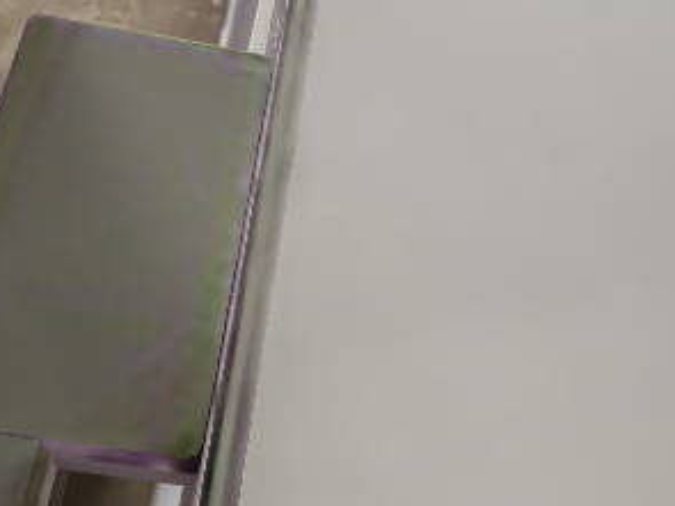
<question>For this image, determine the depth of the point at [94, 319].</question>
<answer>13.0 cm</answer>
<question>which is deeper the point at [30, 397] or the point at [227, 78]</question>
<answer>the point at [227, 78]</answer>
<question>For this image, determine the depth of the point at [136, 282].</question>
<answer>13.5 cm</answer>
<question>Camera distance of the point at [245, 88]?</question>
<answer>15.7 cm</answer>
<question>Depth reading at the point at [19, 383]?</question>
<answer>12.3 cm</answer>
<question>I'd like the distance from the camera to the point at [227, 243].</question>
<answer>14.2 cm</answer>
